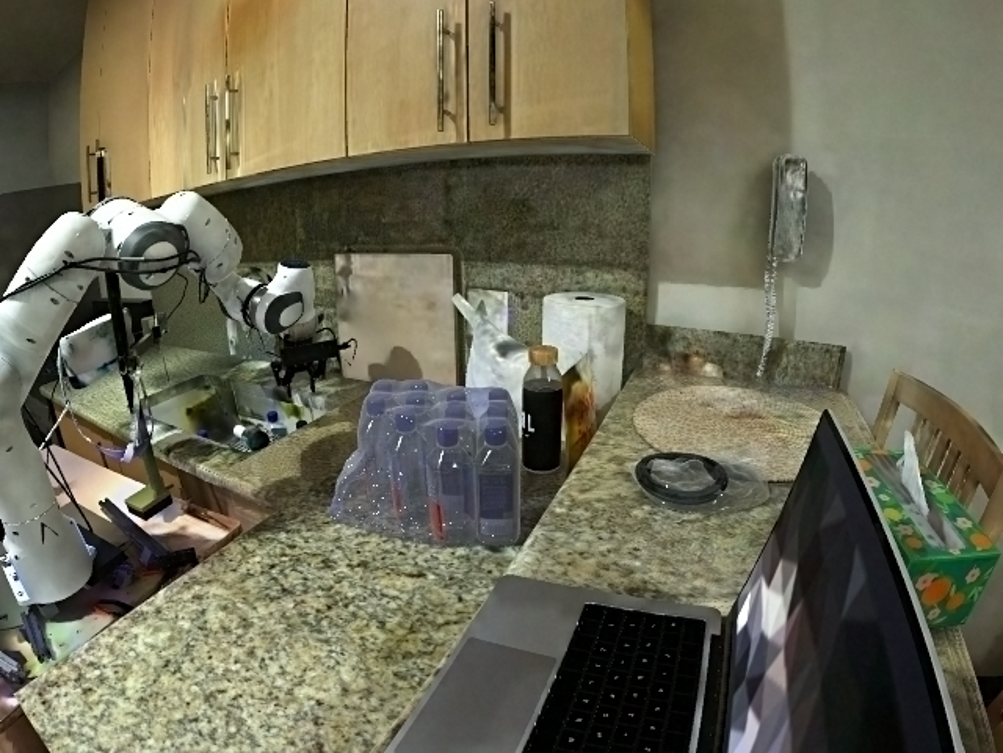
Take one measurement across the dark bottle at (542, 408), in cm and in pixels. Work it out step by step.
Real size ≈ 19.9 cm
Edge pixels: (542, 365), (542, 473)
Size in the image = 473 - 365 = 108 px
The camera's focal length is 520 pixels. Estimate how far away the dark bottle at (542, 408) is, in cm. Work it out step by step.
Depth = focal length * real size / size in the image = 520 * 19.9 / 108 = 95.8 cm
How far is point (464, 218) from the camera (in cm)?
119.1
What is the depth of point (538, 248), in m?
1.141
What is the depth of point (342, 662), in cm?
51.2
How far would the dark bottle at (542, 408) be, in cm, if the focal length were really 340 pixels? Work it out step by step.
Depth = focal length * real size / size in the image = 340 * 19.9 / 108 = 62.6 cm
